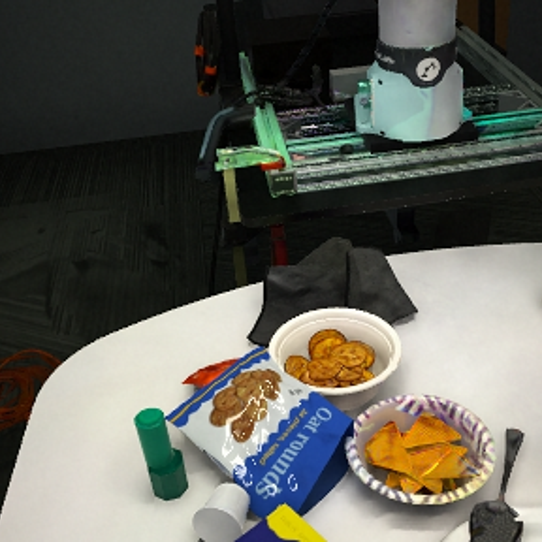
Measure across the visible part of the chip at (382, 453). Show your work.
Physical span ≈ 4.2 cm
Edge pixels: (365, 460), (402, 447)
Span in the image = √((402 − 365)² + (460 − 447)²) = 39 px
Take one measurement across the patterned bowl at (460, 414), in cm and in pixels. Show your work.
Physical span ≈ 14.9 cm
Edge pixels: (346, 449), (494, 449)
Span in the image = 494 − 346 = 148 px
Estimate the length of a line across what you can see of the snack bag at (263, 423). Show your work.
Physical span ≈ 17.5 cm
Edge pixels: (219, 376), (328, 492)
Span in the image = √((328 − 219)² + (492 − 376)²) = 159 px
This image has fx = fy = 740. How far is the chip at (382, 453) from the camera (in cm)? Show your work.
Distance = focal length × physical span ÷ span in the image = 740 × 4.2 ÷ 39 = 79.7 cm
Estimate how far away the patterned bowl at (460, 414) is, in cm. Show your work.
Distance = focal length × physical span ÷ span in the image = 740 × 14.9 ÷ 148 = 74.5 cm
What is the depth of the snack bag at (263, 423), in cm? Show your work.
Distance = focal length × physical span ÷ span in the image = 740 × 17.5 ÷ 159 = 81.4 cm
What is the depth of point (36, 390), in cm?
204.8
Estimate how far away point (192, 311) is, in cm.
104.5
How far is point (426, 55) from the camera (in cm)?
105.1
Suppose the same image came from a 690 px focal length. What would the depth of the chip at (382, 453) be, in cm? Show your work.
Distance = focal length × physical span ÷ span in the image = 690 × 4.2 ÷ 39 = 74.3 cm
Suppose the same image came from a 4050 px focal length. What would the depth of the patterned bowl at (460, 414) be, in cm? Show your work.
Distance = focal length × physical span ÷ span in the image = 4050 × 14.9 ÷ 148 = 407.7 cm
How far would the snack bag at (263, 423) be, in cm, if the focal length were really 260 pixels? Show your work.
Distance = focal length × physical span ÷ span in the image = 260 × 17.5 ÷ 159 = 28.6 cm
